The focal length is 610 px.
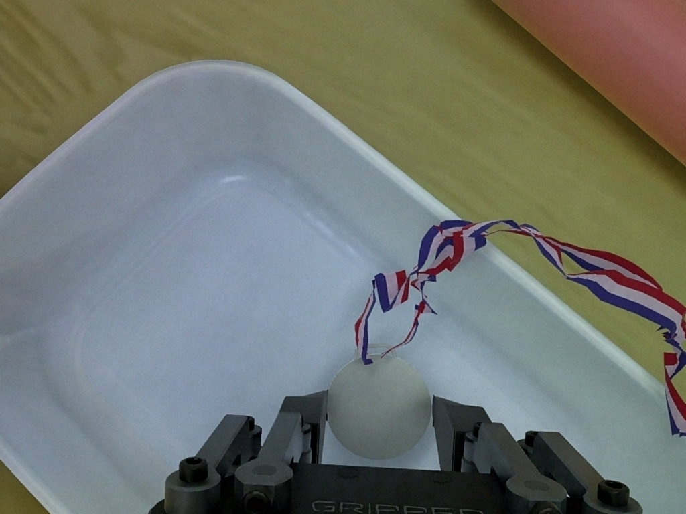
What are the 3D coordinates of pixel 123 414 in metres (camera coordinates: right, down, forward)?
(-0.093, 0.067, 0.262)

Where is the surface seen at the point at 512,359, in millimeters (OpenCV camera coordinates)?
(70, 42, 255)

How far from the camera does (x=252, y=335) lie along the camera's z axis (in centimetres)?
27.0

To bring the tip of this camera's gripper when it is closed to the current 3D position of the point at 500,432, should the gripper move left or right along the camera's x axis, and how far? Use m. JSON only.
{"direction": "right", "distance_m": 0.024}

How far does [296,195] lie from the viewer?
28.2 cm

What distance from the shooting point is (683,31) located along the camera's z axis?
9.91 inches

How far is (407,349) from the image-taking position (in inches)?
10.52

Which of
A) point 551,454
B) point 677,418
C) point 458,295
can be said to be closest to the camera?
point 551,454

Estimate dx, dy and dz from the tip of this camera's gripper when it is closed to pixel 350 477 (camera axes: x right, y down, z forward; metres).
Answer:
(-0.012, -0.005, -0.098)

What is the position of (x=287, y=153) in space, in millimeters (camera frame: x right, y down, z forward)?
(-24, -44, 264)

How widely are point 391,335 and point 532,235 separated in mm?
95

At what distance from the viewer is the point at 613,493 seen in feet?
0.359

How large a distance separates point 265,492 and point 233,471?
3.9 cm

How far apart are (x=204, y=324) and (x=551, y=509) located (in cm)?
19.0

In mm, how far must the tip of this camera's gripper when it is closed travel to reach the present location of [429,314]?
54

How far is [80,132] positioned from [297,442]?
0.141 metres

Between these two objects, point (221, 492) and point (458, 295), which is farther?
point (458, 295)

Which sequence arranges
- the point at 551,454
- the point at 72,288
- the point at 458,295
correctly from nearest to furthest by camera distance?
the point at 551,454
the point at 458,295
the point at 72,288

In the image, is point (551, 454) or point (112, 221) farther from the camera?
point (112, 221)

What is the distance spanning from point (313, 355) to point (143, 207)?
9.9 centimetres

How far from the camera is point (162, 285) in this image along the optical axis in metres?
0.275

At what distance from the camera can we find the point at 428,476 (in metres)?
0.134

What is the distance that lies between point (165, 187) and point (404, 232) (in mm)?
111

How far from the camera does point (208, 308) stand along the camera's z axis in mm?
273

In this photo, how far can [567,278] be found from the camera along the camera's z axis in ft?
0.625

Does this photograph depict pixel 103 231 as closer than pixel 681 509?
No

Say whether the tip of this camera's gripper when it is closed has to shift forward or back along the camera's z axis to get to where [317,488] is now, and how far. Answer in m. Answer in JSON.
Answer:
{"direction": "back", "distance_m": 0.104}
